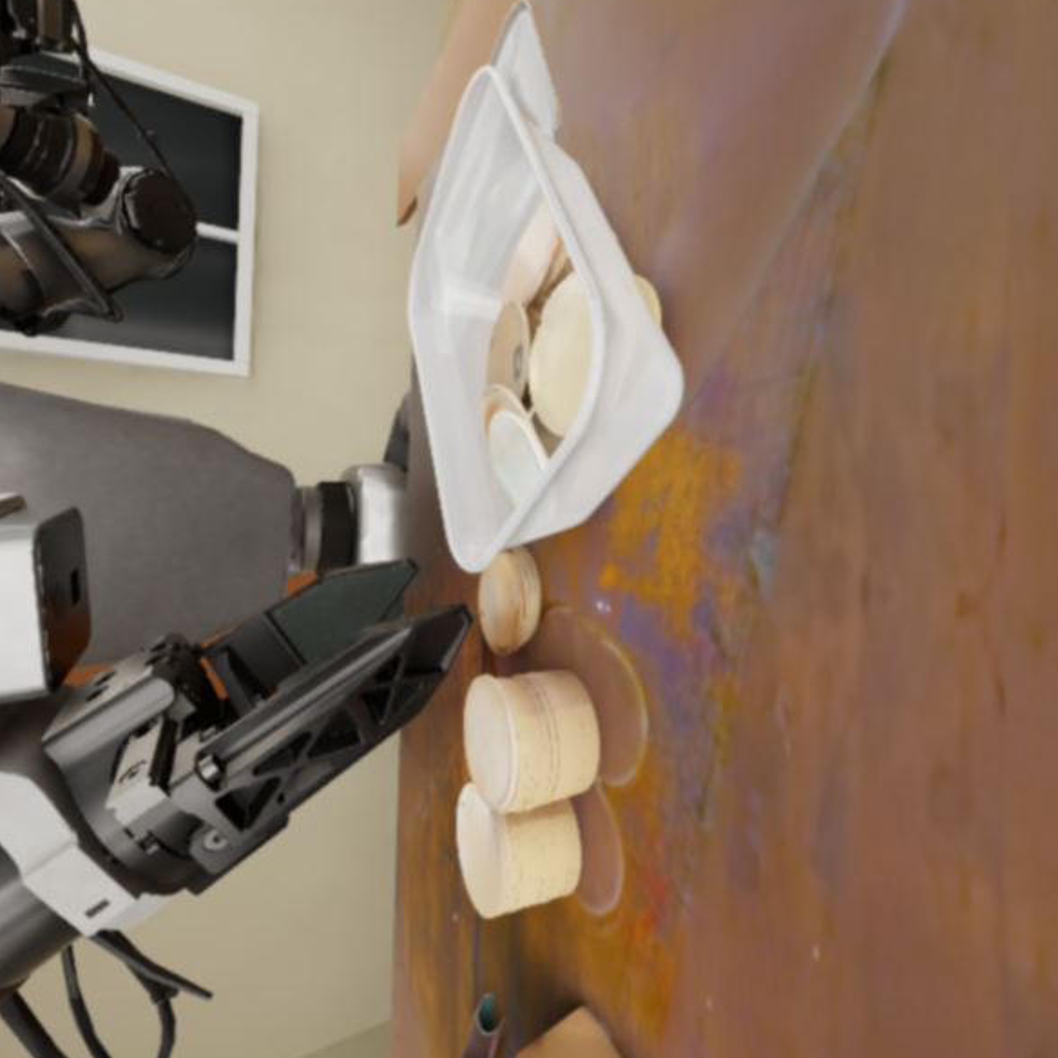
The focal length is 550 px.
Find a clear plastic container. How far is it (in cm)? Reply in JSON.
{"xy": [649, 377], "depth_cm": 16.1}
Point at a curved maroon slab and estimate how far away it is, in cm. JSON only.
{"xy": [479, 1033], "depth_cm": 28.2}
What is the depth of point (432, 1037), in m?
0.37
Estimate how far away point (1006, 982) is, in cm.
10.2
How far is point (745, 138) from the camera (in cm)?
16.2
